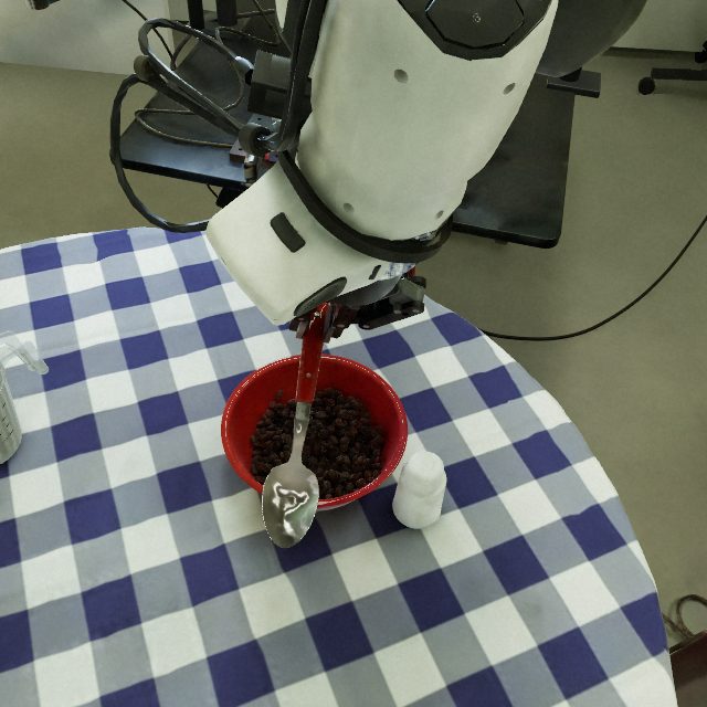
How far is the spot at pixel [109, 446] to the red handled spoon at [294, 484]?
~23.6 centimetres
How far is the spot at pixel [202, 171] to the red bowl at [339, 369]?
~40.1 centimetres
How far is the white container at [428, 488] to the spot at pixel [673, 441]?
~122.0 centimetres
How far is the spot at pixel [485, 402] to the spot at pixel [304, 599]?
~26.9 centimetres
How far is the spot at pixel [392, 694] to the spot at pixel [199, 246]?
~53.9 centimetres
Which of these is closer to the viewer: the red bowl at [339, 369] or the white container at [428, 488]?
the white container
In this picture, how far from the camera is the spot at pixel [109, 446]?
~69.0 centimetres
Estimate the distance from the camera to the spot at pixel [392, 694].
~56.0 centimetres
